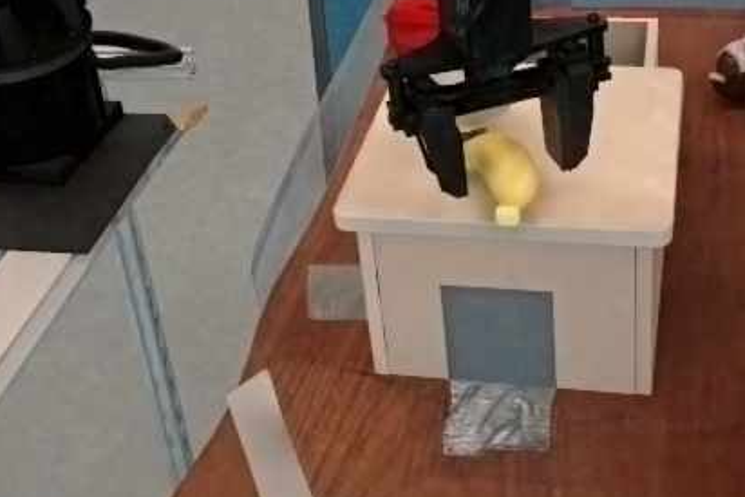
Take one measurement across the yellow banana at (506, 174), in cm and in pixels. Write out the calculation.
Physical span: about 2.2 cm
Endpoints: (488, 184), (533, 160)
Span in the image = sqrt((533 - 488)^2 + (184 - 160)^2) = 51 px
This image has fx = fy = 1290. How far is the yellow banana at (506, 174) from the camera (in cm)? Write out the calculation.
Distance from the camera = focal length * physical span / span in the image = 1290 * 2.2 / 51 = 55.6 cm
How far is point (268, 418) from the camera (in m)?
0.619
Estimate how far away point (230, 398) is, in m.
0.634
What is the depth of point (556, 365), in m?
0.611
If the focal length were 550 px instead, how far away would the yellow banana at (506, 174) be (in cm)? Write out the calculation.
Distance from the camera = focal length * physical span / span in the image = 550 * 2.2 / 51 = 23.7 cm
